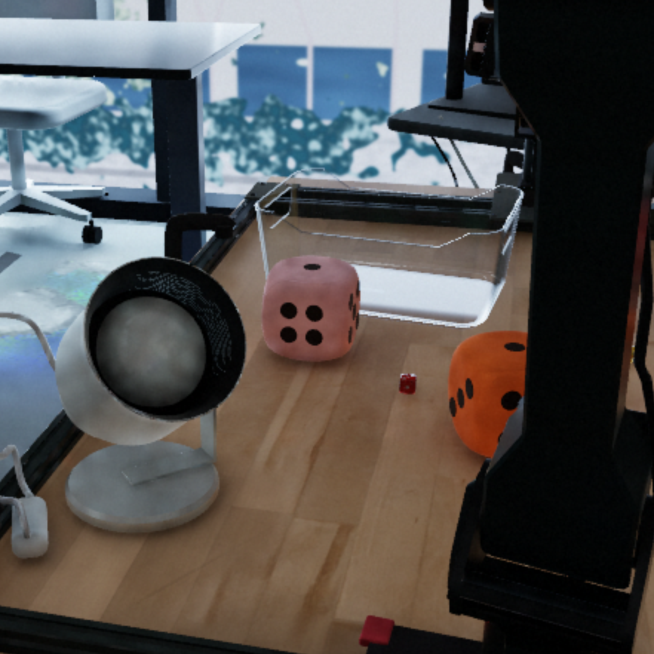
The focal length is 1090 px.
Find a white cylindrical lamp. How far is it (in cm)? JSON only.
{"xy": [184, 340], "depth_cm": 73.4}
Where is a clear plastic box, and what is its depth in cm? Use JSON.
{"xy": [411, 267], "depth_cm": 106.1}
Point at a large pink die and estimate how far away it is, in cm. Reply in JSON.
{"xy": [291, 304], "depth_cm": 99.9}
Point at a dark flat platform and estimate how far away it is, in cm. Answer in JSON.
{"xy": [461, 122], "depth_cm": 204.2}
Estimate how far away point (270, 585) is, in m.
0.712
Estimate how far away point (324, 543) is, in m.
0.754
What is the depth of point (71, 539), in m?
0.763
